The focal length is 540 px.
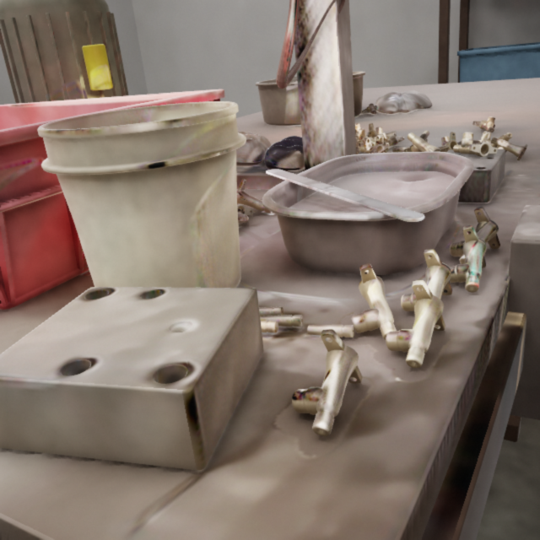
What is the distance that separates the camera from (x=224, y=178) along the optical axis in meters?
0.34

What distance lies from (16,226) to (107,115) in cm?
10.4

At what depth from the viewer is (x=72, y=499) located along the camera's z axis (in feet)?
0.69

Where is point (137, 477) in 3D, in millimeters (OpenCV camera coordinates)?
(-53, 83, 217)

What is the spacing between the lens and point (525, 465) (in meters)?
1.28

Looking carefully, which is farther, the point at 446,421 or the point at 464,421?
the point at 464,421

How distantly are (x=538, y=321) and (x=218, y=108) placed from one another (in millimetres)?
262

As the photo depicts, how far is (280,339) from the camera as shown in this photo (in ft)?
1.01

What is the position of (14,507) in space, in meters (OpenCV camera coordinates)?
(-0.098, 0.091, 0.208)

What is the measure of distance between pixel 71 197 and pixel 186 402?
0.608ft

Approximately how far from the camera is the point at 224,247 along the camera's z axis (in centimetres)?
35.9

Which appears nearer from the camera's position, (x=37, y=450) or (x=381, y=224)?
(x=37, y=450)

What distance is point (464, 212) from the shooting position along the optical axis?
1.618ft

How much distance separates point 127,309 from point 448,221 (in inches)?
10.81

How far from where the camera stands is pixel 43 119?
68.0 centimetres

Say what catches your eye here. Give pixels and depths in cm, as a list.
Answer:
- pipe fitting [329,398]: 23.0 cm
- cream plastic bucket [127,218]: 32.1 cm
- block [114,352]: 23.4 cm

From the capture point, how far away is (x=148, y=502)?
204 mm

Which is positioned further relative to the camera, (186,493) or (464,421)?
(464,421)
